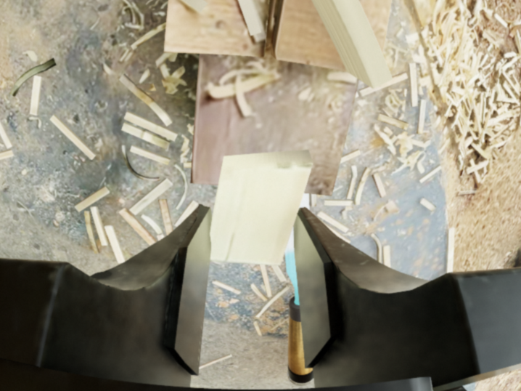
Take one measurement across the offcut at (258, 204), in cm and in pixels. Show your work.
Real size ≈ 3.3 cm
Edges: (215, 197), (297, 212)
Apparent size = sqrt((297 - 215)^2 + (212 - 197)^2) = 83 px
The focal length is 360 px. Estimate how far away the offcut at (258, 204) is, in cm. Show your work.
Distance = focal length * real size / apparent size = 360 * 3.3 / 83 = 14.3 cm
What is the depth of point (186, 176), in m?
0.298
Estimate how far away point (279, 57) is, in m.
0.130
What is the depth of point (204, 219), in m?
0.125
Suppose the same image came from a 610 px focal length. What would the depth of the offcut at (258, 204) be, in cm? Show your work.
Distance = focal length * real size / apparent size = 610 * 3.3 / 83 = 24.3 cm
